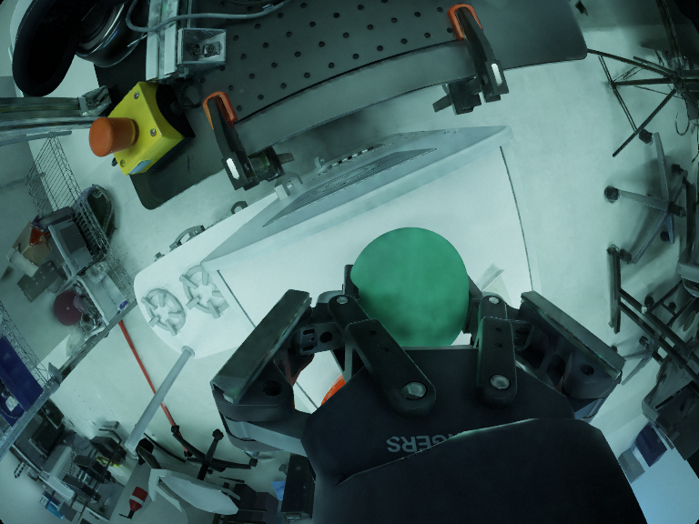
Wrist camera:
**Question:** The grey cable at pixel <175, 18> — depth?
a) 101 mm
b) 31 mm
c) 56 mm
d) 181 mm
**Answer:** d) 181 mm

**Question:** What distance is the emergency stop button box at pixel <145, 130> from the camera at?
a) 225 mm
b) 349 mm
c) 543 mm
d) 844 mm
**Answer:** a) 225 mm

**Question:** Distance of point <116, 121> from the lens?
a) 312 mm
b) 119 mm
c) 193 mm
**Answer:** c) 193 mm

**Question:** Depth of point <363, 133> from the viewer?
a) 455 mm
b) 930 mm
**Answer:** b) 930 mm

